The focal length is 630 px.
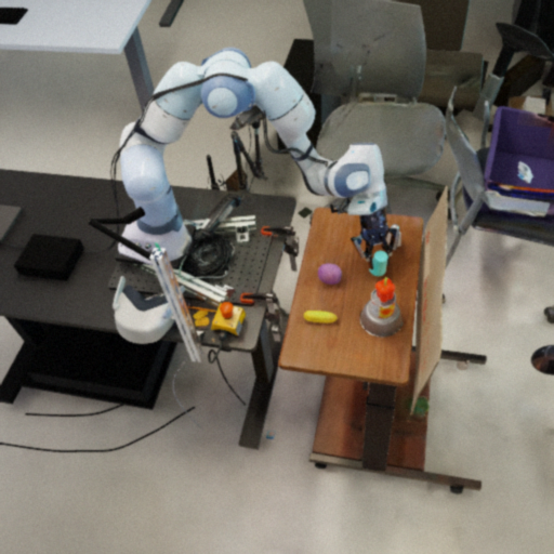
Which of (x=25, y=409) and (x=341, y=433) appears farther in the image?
(x=25, y=409)

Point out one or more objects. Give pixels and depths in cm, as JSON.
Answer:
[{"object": "grey chair", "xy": [473, 173], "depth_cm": 217.3}, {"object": "white equipment", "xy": [154, 312], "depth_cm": 176.1}, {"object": "cardboard sheet", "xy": [431, 292], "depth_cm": 174.9}, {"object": "turquoise cup", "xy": [381, 258], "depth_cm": 178.0}, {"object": "flat black box", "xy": [45, 251], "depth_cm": 197.5}, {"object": "purple rounded toy", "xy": [331, 271], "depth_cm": 181.3}]

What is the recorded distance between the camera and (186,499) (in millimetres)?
2263

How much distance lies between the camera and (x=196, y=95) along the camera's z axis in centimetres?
150.7

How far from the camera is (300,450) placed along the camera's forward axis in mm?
2344

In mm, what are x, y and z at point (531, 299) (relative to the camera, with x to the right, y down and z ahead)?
(1080, 94, 2686)

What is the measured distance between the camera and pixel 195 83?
4.779 feet

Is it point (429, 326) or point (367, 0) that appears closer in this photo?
point (429, 326)

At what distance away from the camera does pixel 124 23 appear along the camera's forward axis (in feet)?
9.601

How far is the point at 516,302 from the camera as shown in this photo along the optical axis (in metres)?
2.681

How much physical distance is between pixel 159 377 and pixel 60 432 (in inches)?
17.15

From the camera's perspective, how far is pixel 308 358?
1.704 meters

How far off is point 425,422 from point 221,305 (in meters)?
1.006

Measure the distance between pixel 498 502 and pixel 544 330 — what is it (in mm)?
766

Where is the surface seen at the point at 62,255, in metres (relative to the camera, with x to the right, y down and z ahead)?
(-0.663, -0.065, 1.958)

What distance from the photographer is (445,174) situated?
10.464 ft

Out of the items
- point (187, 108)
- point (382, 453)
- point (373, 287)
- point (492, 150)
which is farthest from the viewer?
point (492, 150)

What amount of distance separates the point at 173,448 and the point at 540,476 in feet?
4.342
